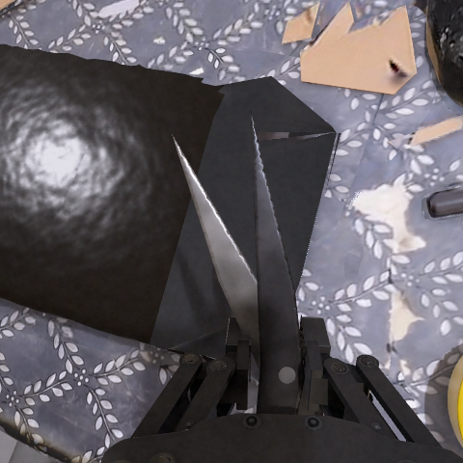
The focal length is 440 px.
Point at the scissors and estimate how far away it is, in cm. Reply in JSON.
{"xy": [276, 335], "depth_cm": 15.5}
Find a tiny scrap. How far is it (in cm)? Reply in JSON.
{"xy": [303, 20], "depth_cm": 40.7}
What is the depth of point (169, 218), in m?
0.27
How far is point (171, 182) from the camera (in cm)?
27.8
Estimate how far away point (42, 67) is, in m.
0.32
